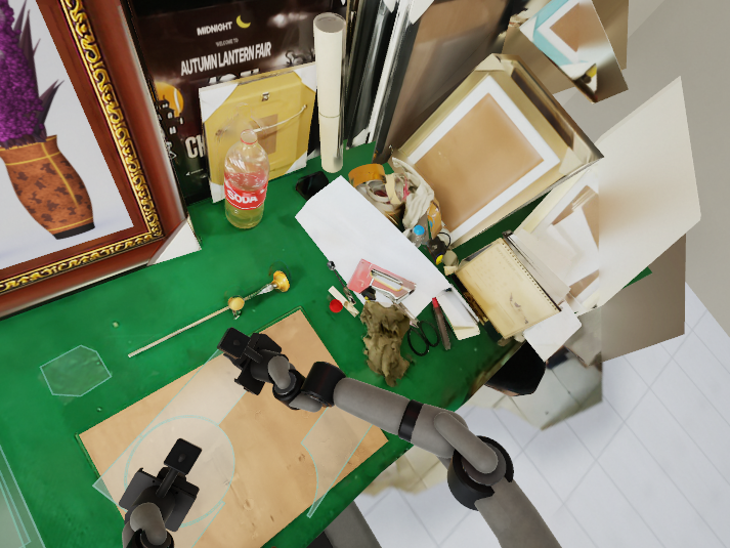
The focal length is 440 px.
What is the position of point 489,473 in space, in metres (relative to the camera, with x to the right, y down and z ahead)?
(0.177, 0.281, 0.621)

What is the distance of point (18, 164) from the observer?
65.2 centimetres

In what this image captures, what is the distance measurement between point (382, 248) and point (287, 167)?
31.0 cm

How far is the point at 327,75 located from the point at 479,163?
1.346 ft

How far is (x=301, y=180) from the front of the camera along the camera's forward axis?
1.11 meters

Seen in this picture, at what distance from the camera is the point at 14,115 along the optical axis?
1.973 feet

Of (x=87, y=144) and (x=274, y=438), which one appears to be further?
(x=274, y=438)

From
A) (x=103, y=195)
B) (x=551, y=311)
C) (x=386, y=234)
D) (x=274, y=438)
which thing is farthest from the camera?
(x=386, y=234)

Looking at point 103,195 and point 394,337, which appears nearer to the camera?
point 103,195

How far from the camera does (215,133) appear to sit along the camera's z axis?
2.857 feet

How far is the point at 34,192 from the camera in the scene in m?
0.70

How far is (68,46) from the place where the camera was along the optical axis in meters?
0.57

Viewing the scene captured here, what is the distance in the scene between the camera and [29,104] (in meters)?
0.60

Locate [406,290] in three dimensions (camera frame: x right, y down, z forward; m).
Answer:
(0.103, 0.039, 1.070)

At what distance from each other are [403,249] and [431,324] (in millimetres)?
193

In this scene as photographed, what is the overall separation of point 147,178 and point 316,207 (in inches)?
16.15

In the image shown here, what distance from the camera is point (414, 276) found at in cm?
110.2
